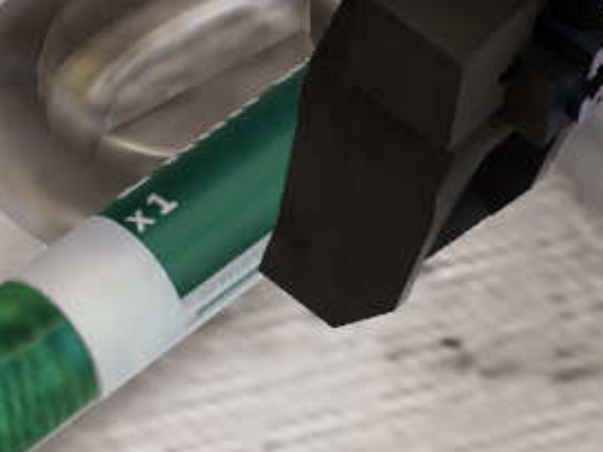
- How far away does the green marker at <109, 291> sit from the point where this was shot in millimeters? Use a full sentence.
- The estimated depth of the green marker at <109, 291> from the camera is 421 millimeters.
- Quick check: how far is pixel <304, 40> from the green marker at <109, 291> in millimeters? Use a full sentence.
- The 3D distance between pixel <304, 40> and the green marker at <109, 291> comes to 56 millimeters.
- Give me the range from the camera to pixel <74, 96>. Report lengths in millimeters. Use a full sentence.
- Seen from the camera, pixel <74, 96> lies at a depth of 448 millimeters.
- does the camera sit more than 220 millimeters from pixel <304, 40>
Write 1 for yes and 0 for no.
- 1
- Depth check: is pixel <313, 278> in front of pixel <530, 364> from the camera's point of view? Write 1 for yes and 0 for no.
- 1
- distance camera pixel <38, 406>
Report lengths in millimeters. Use a full sentence.
- From the viewpoint of this photo, pixel <38, 406> is 416 millimeters away.
- So how far away from us is pixel <167, 96> in this picture in millimeters? Tell me briefly.
- The picture puts pixel <167, 96> at a depth of 454 millimeters.
